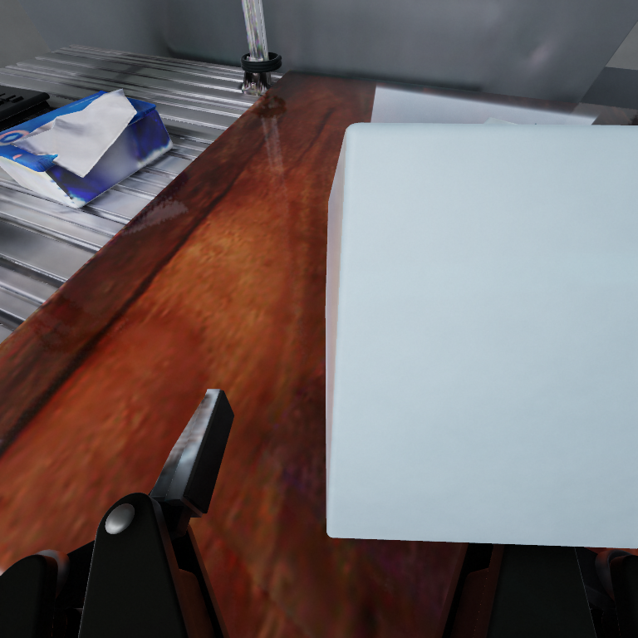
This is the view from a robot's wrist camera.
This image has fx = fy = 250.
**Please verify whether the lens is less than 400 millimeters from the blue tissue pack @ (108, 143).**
yes

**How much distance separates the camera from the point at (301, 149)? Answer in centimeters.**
30.5 centimeters

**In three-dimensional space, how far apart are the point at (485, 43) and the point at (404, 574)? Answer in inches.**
23.7 inches

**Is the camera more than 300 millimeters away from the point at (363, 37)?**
yes

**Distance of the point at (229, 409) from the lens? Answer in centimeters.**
10.3 centimeters

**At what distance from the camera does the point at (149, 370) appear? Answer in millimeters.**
162 millimeters

